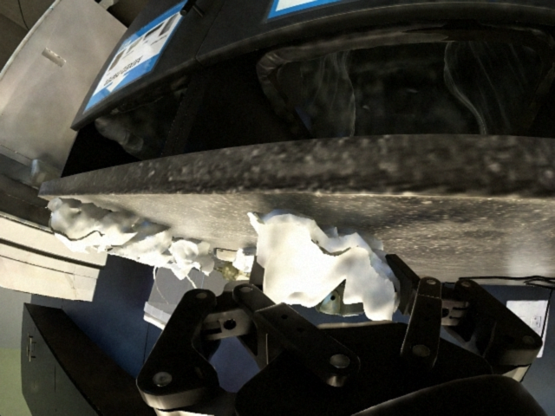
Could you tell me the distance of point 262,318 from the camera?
90 millimetres

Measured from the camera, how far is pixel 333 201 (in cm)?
14.7

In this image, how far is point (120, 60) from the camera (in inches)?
18.38

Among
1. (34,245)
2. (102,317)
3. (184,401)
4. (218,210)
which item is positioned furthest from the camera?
(102,317)

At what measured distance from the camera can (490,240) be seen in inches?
6.36

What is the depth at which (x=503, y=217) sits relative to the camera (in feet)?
0.379

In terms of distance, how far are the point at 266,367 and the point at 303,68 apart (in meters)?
0.436

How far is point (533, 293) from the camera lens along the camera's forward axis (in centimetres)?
46.1

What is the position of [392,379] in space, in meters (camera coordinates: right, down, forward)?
(0.033, 0.050, 0.064)

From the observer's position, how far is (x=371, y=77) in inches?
23.08

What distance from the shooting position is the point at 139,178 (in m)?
0.228

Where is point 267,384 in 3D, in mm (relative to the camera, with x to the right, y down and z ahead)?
(-3, 49, 66)

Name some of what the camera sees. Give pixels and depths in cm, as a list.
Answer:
- bin cabinet door [146,59]: 36.9 cm
- crumpled white material [318,263]: 15.4 cm
- black cable [541,279]: 30.1 cm

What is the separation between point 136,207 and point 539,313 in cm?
88.3

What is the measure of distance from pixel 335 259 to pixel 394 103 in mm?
531

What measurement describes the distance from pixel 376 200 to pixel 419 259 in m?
0.209

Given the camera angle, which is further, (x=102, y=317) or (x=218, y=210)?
(x=102, y=317)

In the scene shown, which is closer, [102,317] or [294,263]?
[294,263]
